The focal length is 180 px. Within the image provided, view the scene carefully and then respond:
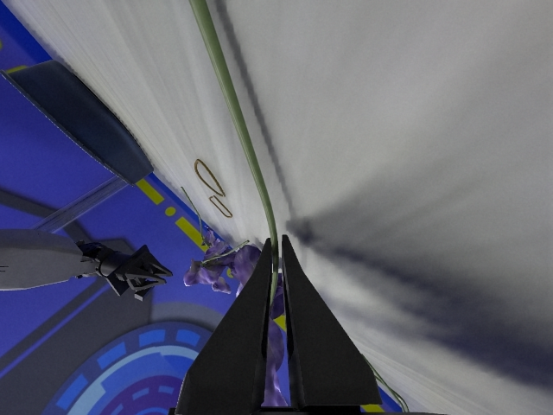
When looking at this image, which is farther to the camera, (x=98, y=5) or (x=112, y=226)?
(x=112, y=226)

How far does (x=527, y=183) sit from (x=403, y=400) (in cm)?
52.0

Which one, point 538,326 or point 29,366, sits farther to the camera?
point 29,366

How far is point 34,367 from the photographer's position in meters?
0.46

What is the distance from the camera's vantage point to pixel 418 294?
74 mm

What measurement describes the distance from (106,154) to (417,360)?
464mm

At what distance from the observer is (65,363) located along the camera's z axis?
1.547ft

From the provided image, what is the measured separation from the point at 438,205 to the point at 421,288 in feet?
0.15

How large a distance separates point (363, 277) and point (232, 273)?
0.40 meters

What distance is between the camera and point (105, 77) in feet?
0.56

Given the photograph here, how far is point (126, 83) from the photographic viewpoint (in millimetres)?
140

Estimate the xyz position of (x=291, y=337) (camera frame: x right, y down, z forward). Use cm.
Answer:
(0.8, 6.7, 9.3)

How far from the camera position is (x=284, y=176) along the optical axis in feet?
0.27

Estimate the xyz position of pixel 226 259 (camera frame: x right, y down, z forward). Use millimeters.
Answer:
(-112, 118, 406)

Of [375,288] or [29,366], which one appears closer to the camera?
[375,288]

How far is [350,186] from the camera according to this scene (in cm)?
5.8

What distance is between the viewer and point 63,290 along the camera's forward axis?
53.1 centimetres
